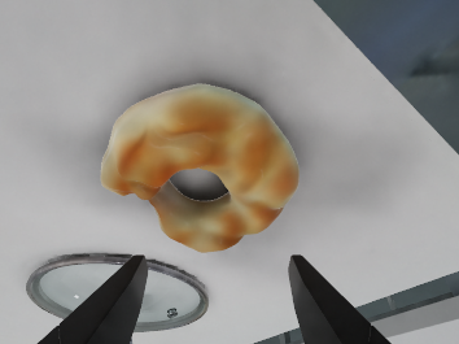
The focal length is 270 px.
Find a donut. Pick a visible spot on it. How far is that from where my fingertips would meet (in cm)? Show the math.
Where the fingertips would meet: at (218, 260), depth ≈ 10.7 cm
Donut: at (249, 168), depth ≈ 12.3 cm
Forward = object depth − fingertip depth = 12.3 − 10.7 = 1.6 cm
Right of the fingertips ≈ 1.4 cm
Down from the fingertips ≈ -3.7 cm
Distance = √(forward² + right² + down²) = √(1.6² + 1.4² + (-3.7)²) = 4.3 cm
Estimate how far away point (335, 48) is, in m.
0.111
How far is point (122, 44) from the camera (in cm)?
10.9
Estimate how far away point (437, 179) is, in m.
0.164
